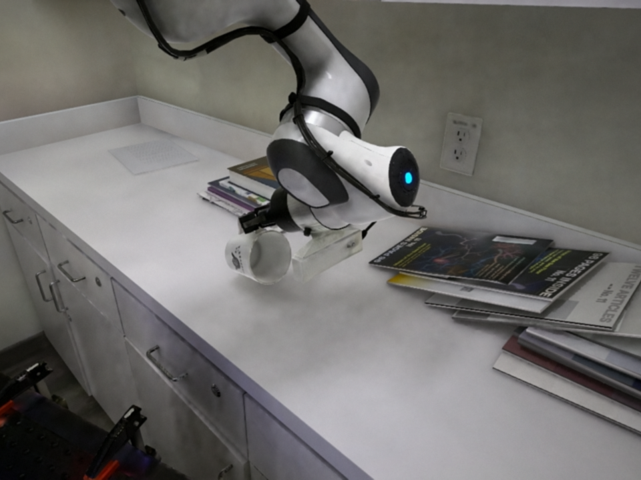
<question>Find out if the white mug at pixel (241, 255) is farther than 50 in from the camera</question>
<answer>Nope.</answer>
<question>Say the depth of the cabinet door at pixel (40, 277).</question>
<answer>57.7 in.</answer>
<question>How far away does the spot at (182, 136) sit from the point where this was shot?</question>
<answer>65.7 in.</answer>
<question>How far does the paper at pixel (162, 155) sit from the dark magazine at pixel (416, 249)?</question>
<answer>36.7 in.</answer>
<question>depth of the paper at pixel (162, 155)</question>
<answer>59.2 in.</answer>
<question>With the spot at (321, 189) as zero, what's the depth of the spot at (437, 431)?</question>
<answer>3.3 in.</answer>
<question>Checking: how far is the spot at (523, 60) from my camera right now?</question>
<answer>33.6 in.</answer>
